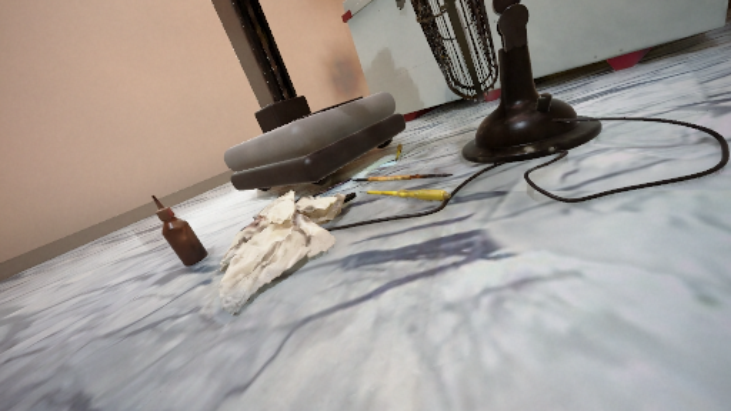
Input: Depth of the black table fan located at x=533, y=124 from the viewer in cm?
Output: 42.8 centimeters
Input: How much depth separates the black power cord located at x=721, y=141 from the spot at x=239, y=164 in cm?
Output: 55.9 centimeters
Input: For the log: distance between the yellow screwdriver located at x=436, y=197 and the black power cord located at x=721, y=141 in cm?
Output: 30.5 centimeters
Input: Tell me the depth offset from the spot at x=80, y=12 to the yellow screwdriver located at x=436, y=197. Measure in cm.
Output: -91.8 centimeters
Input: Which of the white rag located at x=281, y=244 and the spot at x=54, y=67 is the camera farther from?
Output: the spot at x=54, y=67
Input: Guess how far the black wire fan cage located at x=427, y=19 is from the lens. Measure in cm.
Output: 32.4 centimeters
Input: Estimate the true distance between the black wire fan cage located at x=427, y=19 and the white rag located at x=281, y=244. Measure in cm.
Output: 36.4 centimeters
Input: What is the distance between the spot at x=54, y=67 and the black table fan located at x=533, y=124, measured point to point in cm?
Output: 206.6 centimeters
